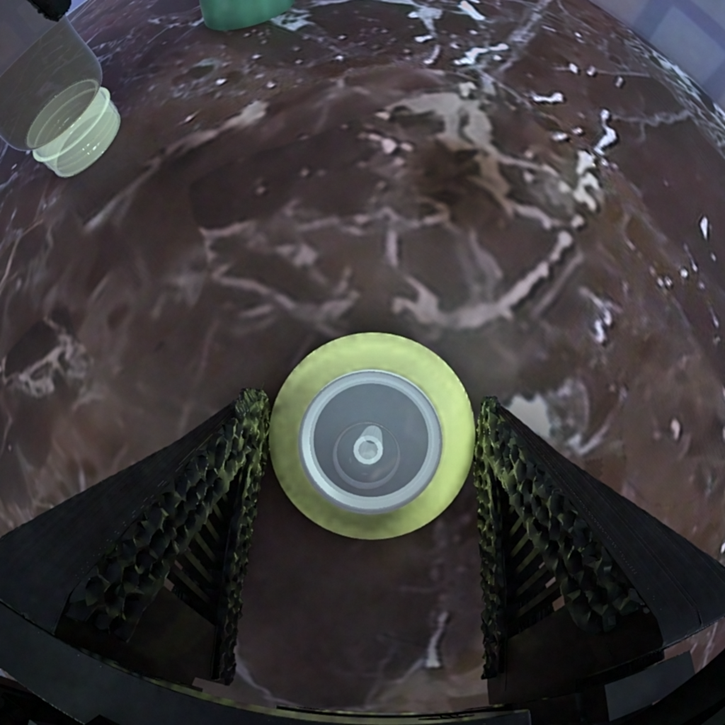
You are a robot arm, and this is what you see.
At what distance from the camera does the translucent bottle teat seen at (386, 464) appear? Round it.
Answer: 6 centimetres.
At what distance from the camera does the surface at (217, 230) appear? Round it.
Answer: 13 centimetres.
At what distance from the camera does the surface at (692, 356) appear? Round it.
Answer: 12 centimetres.
